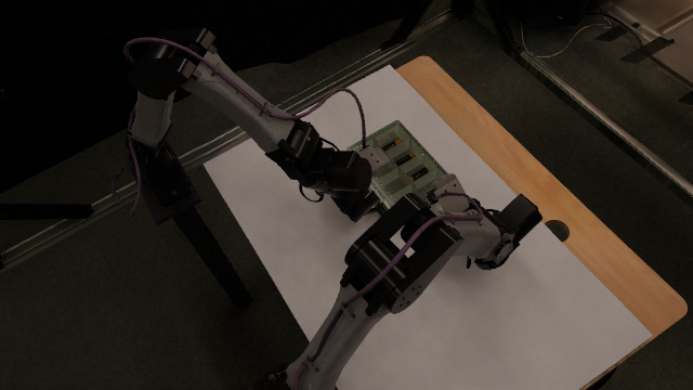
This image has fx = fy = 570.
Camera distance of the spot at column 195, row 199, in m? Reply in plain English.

Approximately 1.21 meters.

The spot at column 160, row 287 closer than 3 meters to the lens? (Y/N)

Y

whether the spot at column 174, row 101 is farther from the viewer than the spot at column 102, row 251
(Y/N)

Y

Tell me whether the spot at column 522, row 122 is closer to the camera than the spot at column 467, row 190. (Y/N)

N

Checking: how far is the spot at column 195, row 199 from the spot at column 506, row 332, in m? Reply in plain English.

Close to 0.67 meters.

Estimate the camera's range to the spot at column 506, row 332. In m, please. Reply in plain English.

Its depth is about 1.00 meters.

